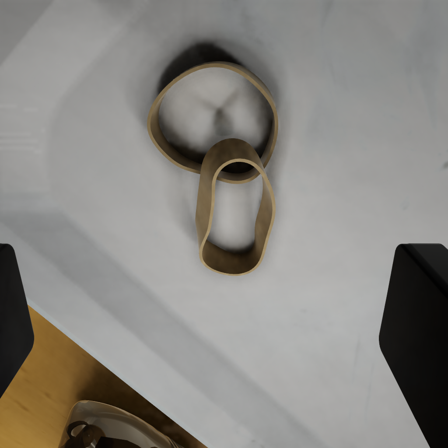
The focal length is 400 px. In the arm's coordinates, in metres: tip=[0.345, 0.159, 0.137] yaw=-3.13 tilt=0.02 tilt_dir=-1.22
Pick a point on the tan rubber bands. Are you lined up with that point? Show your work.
Tan rubber bands: at (158, 140)
Where the gripper would land: (213, 190)
Offset right in the picture ≈ -0.019 m
Offset up in the picture ≈ 0.013 m
Picture right, in the arm's axes = (cos(yaw), sin(yaw)) = (cos(-3.13), sin(-3.13)) = (-1.000, -0.012)
Picture up, in the arm's axes = (-sin(yaw), cos(yaw)) = (0.012, -1.000)
Move = offset right × picture right + offset up × picture up = -0.019 × (-1.000, -0.012) + 0.013 × (0.012, -1.000) = (0.019, -0.013) m
New position = tip + move = (0.345, 0.159) + (0.019, -0.013) = (0.364, 0.146) m
Length of the move = √(0.019² + (-0.013)²) = 0.023 m
Lined up (within 0.02 m)? 0.023 ≥ 0.02, so no
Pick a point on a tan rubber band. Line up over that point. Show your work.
Tan rubber band: at (211, 258)
Where the gripper would land: (213, 190)
Offset right in the picture ≈ -0.001 m
Offset up in the picture ≈ -0.032 m
Picture right, in the arm's axes = (cos(yaw), sin(yaw)) = (cos(-3.13), sin(-3.13)) = (-1.000, -0.012)
Picture up, in the arm's axes = (-sin(yaw), cos(yaw)) = (0.012, -1.000)
Move = offset right × picture right + offset up × picture up = -0.001 × (-1.000, -0.012) + (-0.032) × (0.012, -1.000) = (0.001, 0.032) m
New position = tip + move = (0.345, 0.159) + (0.001, 0.032) = (0.346, 0.191) m
Length of the move = √(0.001² + 0.032²) = 0.032 m
Lined up before the move (within 0.02 m)? 0.032 ≥ 0.02, so no
